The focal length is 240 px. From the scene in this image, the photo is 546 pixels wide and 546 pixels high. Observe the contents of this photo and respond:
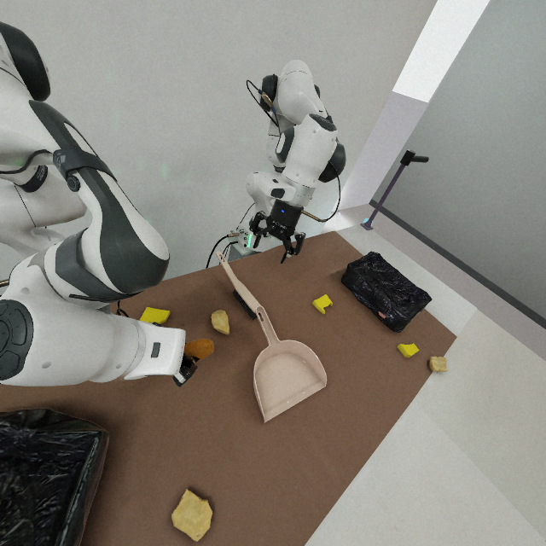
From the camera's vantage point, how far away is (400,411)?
753 mm

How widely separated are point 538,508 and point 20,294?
1.247m

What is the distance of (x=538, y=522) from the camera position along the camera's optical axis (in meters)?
0.644

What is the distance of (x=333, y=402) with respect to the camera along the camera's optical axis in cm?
71.7

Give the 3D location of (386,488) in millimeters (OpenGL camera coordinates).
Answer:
(284, -541, -604)

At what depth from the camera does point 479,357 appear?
1.015 m

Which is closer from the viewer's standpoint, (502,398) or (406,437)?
(406,437)

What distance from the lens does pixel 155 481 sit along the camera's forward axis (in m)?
0.502

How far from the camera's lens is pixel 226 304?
853 mm

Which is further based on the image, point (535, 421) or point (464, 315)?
point (464, 315)

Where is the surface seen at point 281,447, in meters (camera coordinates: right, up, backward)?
(0.022, -0.437, -0.603)

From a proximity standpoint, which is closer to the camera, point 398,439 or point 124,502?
point 124,502

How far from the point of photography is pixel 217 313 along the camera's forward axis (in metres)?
0.797

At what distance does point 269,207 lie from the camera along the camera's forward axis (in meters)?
1.095

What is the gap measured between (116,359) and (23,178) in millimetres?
523

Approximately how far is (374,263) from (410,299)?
22.8 centimetres

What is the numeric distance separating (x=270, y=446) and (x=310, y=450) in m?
0.106
